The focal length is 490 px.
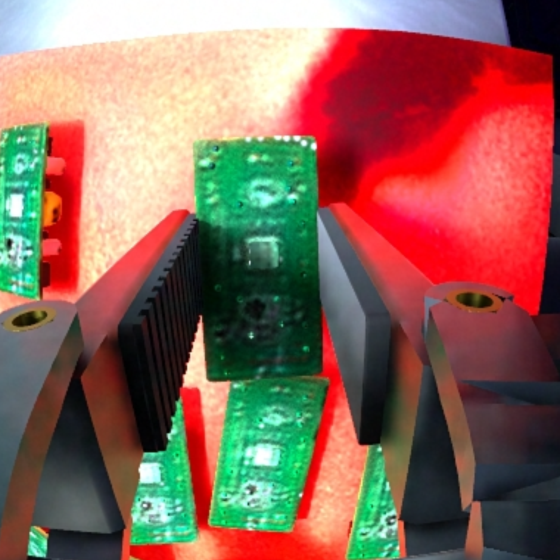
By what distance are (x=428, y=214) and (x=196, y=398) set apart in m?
0.09

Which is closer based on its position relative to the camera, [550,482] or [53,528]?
[550,482]

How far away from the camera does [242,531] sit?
0.529ft

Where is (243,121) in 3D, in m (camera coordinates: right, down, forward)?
(-0.011, -0.048, 0.142)

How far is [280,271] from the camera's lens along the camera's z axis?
0.370 feet

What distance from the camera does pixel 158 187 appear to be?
14.9 cm

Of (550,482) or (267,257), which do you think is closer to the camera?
(550,482)

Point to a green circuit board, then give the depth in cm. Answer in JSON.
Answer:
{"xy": [254, 302], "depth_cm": 11.3}

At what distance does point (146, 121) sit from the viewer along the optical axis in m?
0.15

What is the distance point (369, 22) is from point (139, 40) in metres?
0.07

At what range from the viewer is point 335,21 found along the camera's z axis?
137 millimetres

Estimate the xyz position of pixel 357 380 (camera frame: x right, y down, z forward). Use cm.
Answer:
(1.1, 1.4, 6.5)

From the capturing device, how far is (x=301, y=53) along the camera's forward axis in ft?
0.45

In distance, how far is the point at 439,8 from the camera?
0.429 ft

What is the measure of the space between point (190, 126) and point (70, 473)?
119 mm

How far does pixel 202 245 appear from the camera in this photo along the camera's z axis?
110mm

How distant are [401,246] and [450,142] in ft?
0.11

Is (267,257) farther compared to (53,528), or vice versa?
(267,257)
